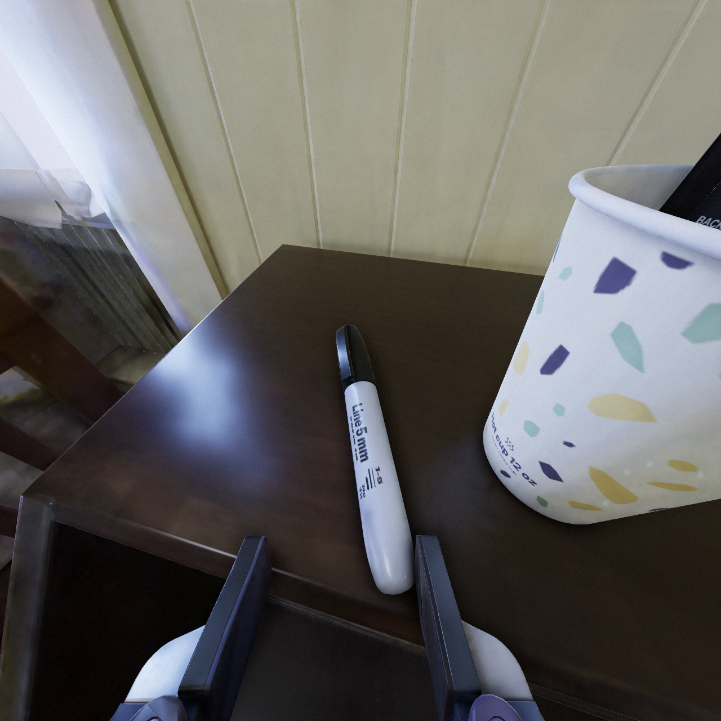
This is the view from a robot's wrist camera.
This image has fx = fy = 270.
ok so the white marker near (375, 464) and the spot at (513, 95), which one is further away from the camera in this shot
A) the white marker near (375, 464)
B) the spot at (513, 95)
B) the spot at (513, 95)

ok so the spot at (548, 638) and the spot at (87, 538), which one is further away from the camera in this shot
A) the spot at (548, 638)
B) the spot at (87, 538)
B) the spot at (87, 538)

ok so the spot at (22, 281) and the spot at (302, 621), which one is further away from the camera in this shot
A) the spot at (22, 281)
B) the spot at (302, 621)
A) the spot at (22, 281)

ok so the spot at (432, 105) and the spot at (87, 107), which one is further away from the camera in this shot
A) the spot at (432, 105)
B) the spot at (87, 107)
B) the spot at (87, 107)

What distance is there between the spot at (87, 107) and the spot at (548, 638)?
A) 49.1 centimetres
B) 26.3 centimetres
A) 49.1 centimetres

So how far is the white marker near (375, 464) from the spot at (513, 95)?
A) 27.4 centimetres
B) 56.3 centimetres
A) 27.4 centimetres

